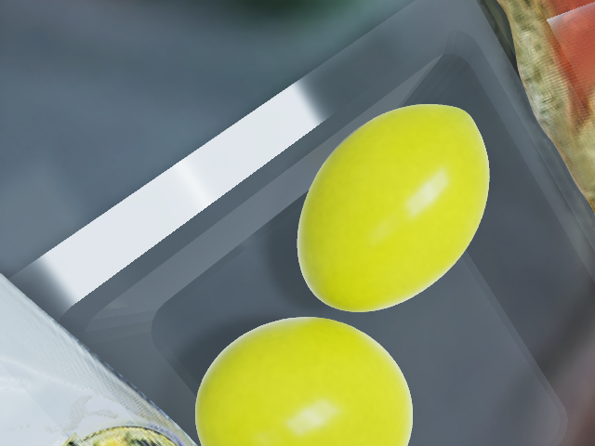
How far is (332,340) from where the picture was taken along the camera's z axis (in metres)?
0.14

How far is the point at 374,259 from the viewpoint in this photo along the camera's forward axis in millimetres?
143

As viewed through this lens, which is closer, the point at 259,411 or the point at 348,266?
the point at 259,411

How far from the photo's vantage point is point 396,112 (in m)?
0.15

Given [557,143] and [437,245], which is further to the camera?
[557,143]

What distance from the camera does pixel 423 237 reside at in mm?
141

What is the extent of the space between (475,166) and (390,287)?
0.04 m

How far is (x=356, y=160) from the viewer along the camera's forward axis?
14.7 centimetres

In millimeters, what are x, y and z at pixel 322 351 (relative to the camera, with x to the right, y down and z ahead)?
(7, 35, 136)

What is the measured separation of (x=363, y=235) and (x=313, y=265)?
0.02 metres

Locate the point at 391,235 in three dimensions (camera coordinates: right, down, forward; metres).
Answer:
(0.027, 0.004, 0.140)

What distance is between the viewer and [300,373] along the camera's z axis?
12.9 cm

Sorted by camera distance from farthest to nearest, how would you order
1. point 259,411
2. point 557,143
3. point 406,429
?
point 557,143
point 406,429
point 259,411

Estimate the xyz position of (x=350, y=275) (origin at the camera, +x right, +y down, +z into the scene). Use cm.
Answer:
(1.6, 1.6, 14.7)

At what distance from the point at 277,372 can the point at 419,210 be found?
0.06m

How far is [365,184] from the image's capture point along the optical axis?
0.14 metres

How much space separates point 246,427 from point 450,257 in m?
0.08

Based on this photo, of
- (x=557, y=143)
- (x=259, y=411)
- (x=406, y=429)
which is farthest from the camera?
(x=557, y=143)

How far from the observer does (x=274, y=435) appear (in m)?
0.12

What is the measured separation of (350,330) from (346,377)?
0.068 feet

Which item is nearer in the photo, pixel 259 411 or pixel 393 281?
pixel 259 411

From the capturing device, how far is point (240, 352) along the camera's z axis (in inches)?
5.37

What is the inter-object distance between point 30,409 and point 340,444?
0.311ft
